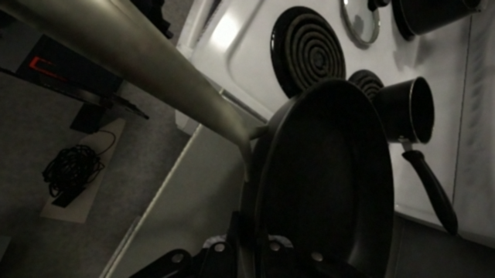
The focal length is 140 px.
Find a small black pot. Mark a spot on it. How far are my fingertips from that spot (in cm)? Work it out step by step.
Where the fingertips would meet: at (247, 223), depth ≈ 11.5 cm
Small black pot: at (397, 104), depth ≈ 28.3 cm
Forward = object depth − fingertip depth = 28.3 − 11.5 = 16.8 cm
Right of the fingertips ≈ 29.4 cm
Down from the fingertips ≈ -13.4 cm
Straight-line distance = √(forward² + right² + down²) = √(16.8² + 29.4² + (-13.4)²) = 36.4 cm
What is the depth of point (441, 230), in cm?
35.9
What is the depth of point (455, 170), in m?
0.33
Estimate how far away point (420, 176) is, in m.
0.26
